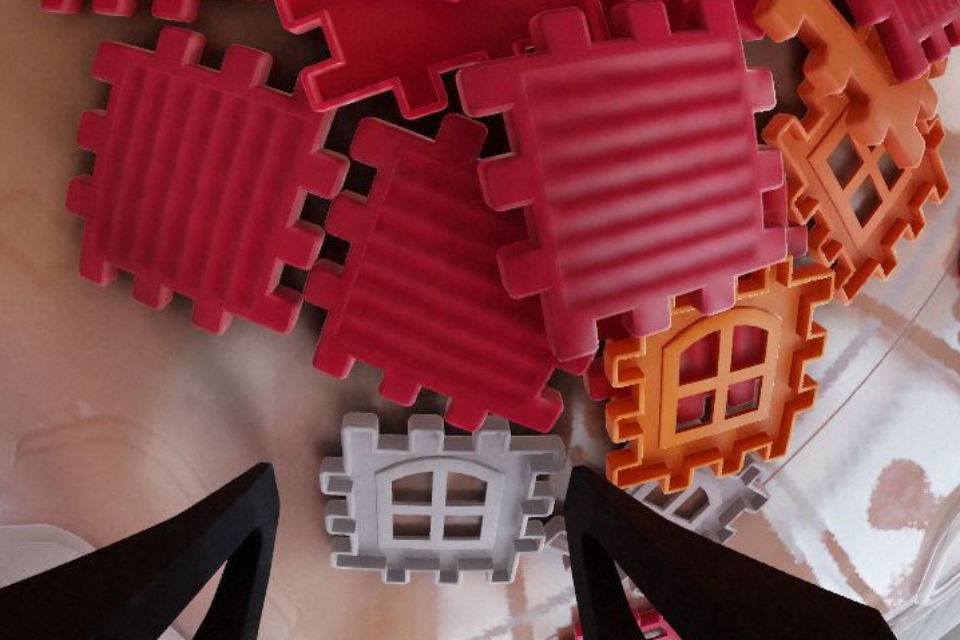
(1) Give the lateral move that would center the gripper on the point at (201, 378). No need to be exact.
Solution: 5cm left
(2) For the gripper to line up with the point at (47, 460), what vertical move in the gripper frame is needed? No need to be exact.
Solution: 1cm down
(3) up/down in my cam frame to face the point at (201, 378)
Solution: up
(4) Do you need to move left to be aligned with the point at (47, 460)? Return a boolean.
Solution: true
(5) depth from camera for the point at (47, 460)
No need to be exact.
Solution: 12cm
